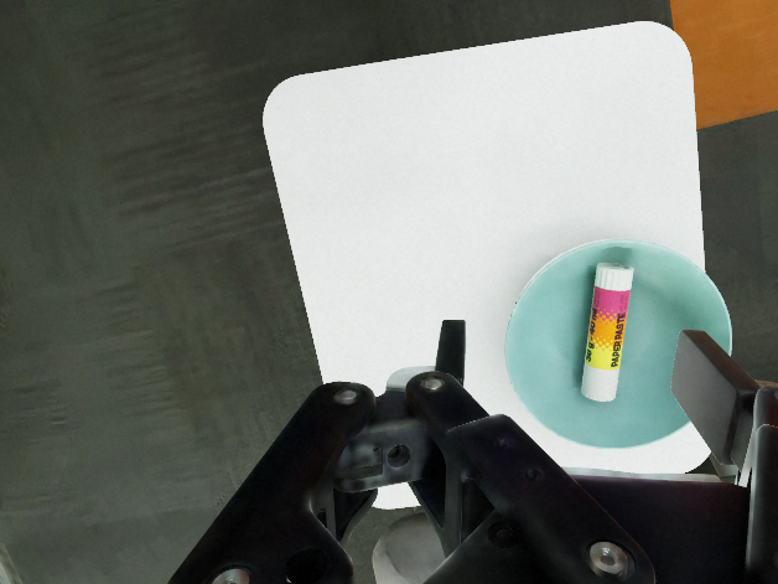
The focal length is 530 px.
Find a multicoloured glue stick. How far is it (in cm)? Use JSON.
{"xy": [606, 308], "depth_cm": 42.8}
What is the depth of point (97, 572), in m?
1.388
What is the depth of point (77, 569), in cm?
139.2
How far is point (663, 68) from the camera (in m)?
0.418
